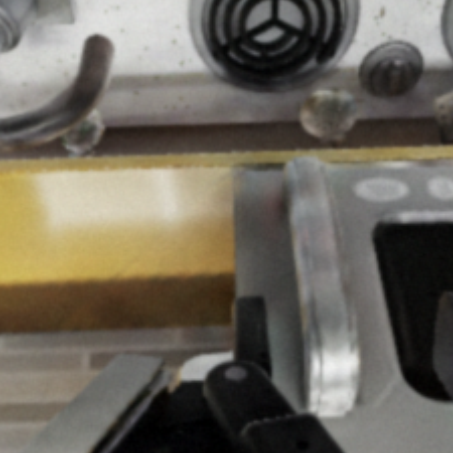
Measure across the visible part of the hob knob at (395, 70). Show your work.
Physical size ≈ 3.4 cm
Edges: (376, 90), (406, 60)
Size in the image = √((406 − 376)² + (90 − 60)²) = 42 px
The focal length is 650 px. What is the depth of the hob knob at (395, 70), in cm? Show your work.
Distance = focal length × physical size ÷ size in the image = 650 × 3.4 ÷ 42 = 52.6 cm
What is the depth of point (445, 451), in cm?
21.4
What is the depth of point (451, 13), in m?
0.51
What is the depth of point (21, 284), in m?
0.37
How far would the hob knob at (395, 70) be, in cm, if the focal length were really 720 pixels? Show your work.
Distance = focal length × physical size ÷ size in the image = 720 × 3.4 ÷ 42 = 58.3 cm
